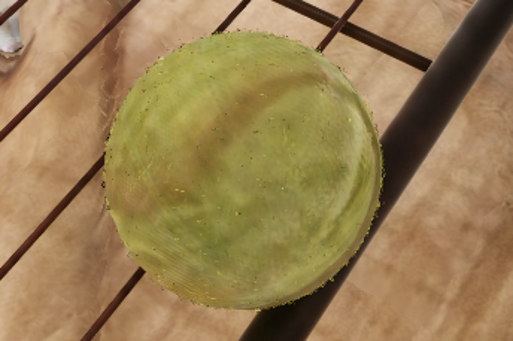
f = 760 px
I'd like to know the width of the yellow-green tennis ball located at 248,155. About 6.1 centimeters across.
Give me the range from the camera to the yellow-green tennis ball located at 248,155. The yellow-green tennis ball located at 248,155 sits about 14.7 centimeters away.
